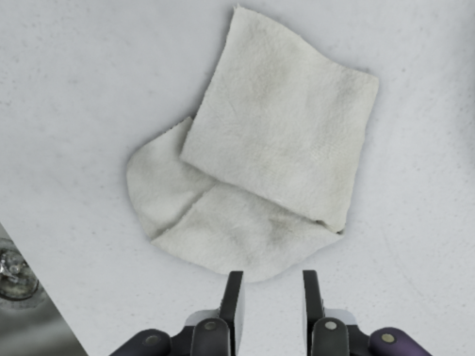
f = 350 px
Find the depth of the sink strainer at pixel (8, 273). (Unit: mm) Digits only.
513
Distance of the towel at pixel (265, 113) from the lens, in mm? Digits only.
244
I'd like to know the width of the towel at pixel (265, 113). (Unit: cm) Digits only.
13.5
